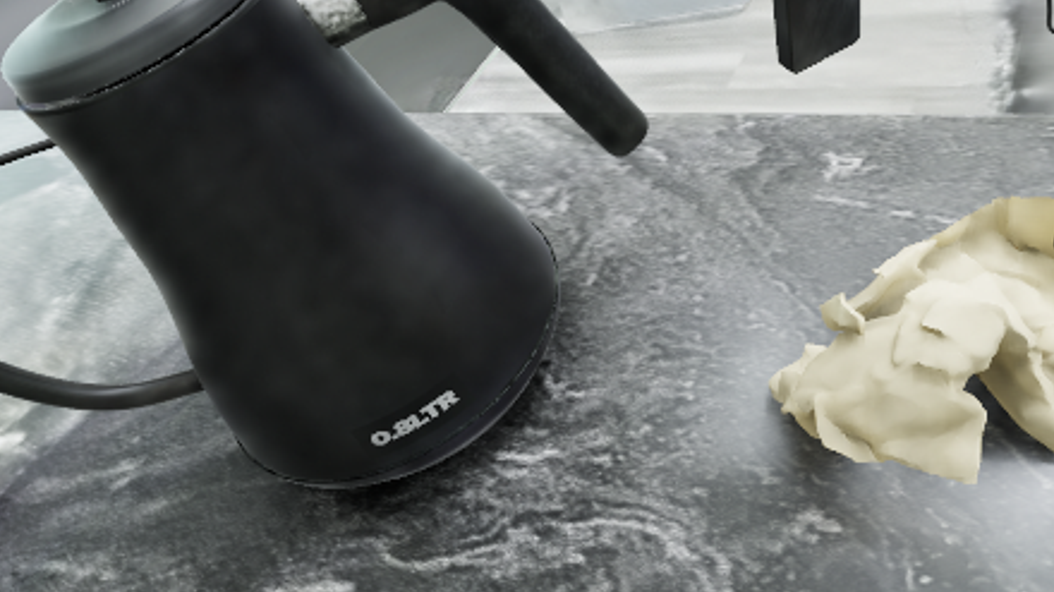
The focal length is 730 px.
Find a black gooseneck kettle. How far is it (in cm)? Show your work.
Location: (303, 245)
Opposite edges: (69, 103), (553, 249)
Span in pixels = √((553 − 69)² + (249 − 103)²) = 506 px
Real span ≈ 16.1 cm
Depth = focal length × real span ÷ span in pixels = 730 × 16.1 ÷ 506 = 23.2 cm
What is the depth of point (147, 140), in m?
0.193
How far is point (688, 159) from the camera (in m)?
0.349
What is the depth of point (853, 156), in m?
0.316
